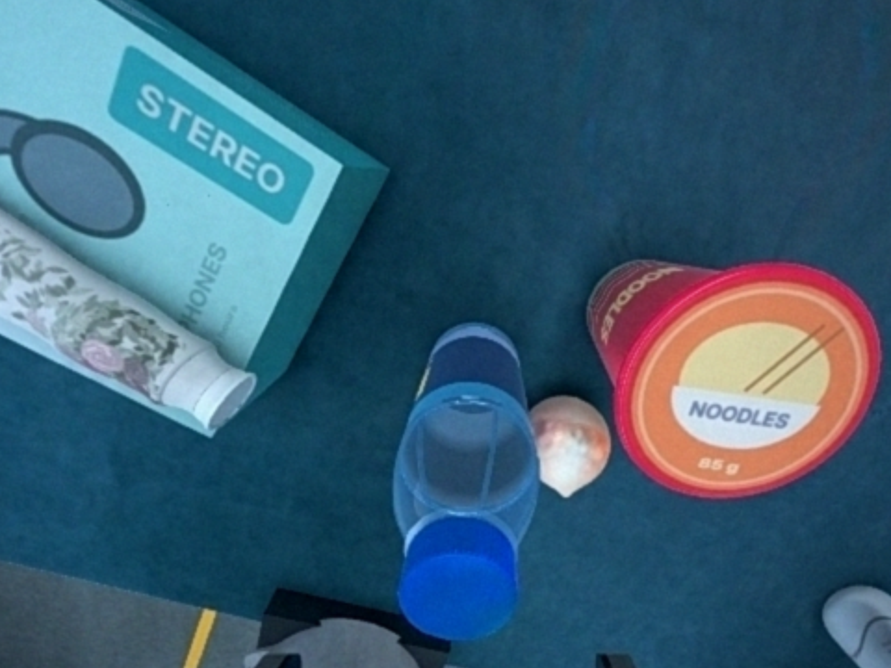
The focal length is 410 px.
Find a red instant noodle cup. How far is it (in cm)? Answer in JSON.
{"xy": [710, 414], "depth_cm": 17.8}
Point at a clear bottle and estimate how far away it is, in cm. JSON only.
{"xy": [453, 455], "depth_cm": 15.4}
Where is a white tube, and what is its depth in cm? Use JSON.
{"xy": [179, 377], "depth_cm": 17.7}
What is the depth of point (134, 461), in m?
0.337
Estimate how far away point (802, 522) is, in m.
0.362
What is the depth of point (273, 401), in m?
0.318
